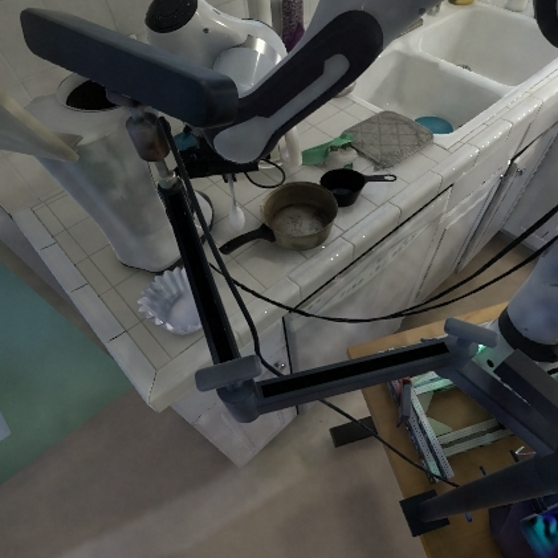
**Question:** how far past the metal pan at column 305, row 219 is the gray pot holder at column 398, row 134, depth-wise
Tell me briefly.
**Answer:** Looks like 15.4 cm.

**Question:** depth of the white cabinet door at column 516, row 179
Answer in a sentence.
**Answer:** I'd estimate 137.2 cm.

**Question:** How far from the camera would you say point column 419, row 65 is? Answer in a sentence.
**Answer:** It's roughly 131.5 cm from the lens.

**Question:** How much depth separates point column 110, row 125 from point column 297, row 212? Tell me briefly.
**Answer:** Estimated 29.9 cm.

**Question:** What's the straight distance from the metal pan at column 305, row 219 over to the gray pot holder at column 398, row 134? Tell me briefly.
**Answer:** approx 38.8 cm

